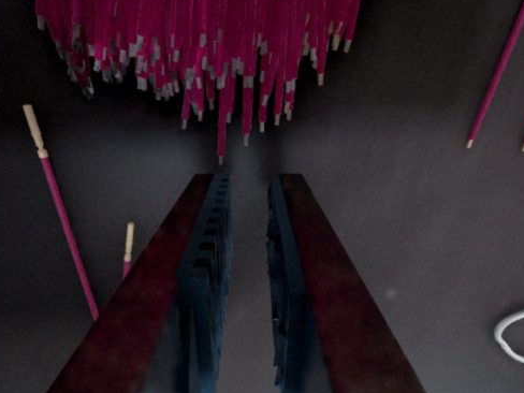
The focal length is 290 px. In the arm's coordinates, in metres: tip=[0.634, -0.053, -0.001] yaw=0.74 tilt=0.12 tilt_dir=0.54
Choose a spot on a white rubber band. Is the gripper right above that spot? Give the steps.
White rubber band: pixel (512, 354)
Going straight down, the gripper lands at: (240, 179)
Error right in the image ~ 0.138 m
Error up in the image ~ -0.100 m
Image right, in the arm's axes = (cos(yaw), sin(yaw)) = (cos(0.74), sin(0.74)) = (0.738, 0.674)
Image up, in the arm's axes = (-sin(yaw), cos(yaw)) = (-0.674, 0.738)
Move = error right * image right + error up * image up = 0.138 * (0.738, 0.674) + (-0.100) * (-0.674, 0.738) = (0.169, 0.019) m
Goal = tip + move = (0.634, -0.053) + (0.169, 0.019) = (0.803, -0.034) m
Length of the move = sqrt(0.169**2 + 0.019**2) = 0.170 m
Lined up (within 0.02 m)? 0.170 >= 0.02, so no
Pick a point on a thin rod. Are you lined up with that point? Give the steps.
Thin rod: pixel (169, 0)
Going straight down, the gripper lands at: (240, 179)
Error right in the image ~ -0.017 m
Error up in the image ~ 0.051 m
Image right, in the arm's axes = (cos(yaw), sin(yaw)) = (cos(0.74), sin(0.74)) = (0.738, 0.674)
Image up, in the arm's axes = (-sin(yaw), cos(yaw)) = (-0.674, 0.738)
Move = error right * image right + error up * image up = -0.017 * (0.738, 0.674) + 0.051 * (-0.674, 0.738) = (-0.047, 0.026) m
Goal = tip + move = (0.634, -0.053) + (-0.047, 0.026) = (0.587, -0.027) m
Length of the move = sqrt((-0.047)**2 + 0.026**2) = 0.054 m
Lined up (within 0.02 m)? 0.054 >= 0.02, so no
